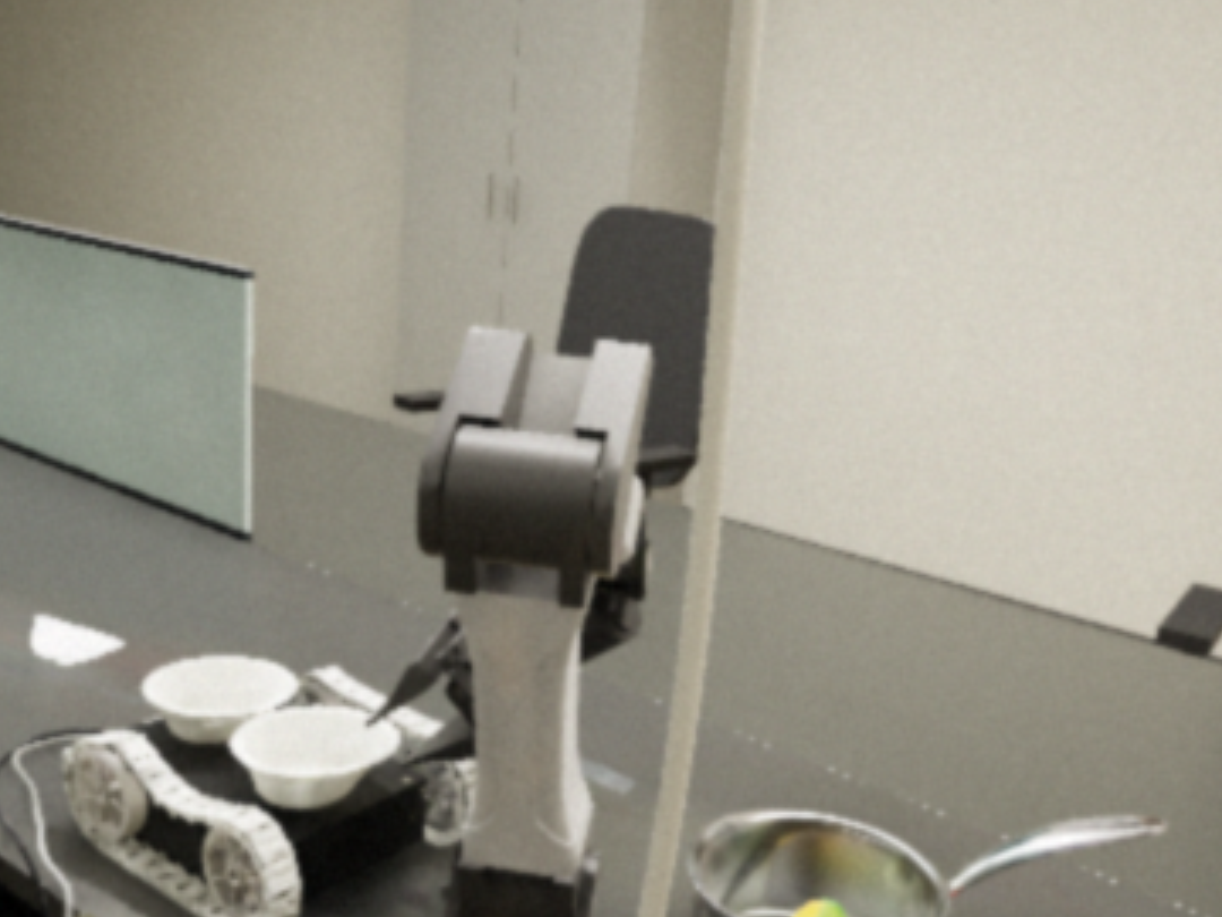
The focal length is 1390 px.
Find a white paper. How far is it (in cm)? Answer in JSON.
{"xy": [96, 643], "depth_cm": 143.8}
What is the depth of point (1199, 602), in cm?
203.4
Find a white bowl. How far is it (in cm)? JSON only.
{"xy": [273, 748], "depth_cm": 106.0}
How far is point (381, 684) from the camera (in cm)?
140.6
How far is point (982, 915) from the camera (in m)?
1.084
